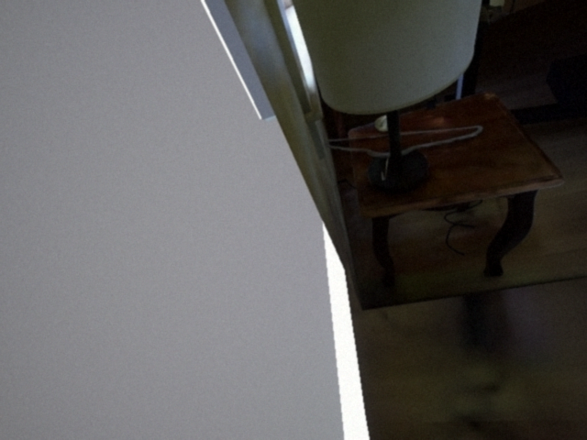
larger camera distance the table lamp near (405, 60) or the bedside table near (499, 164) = bedside table
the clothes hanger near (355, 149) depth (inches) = 30.5
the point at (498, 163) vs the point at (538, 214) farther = point at (538, 214)
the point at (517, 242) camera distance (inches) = 28.9
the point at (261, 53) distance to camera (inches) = 15.2
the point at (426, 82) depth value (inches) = 15.5
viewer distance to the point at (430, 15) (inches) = 12.9
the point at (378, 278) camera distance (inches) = 42.5
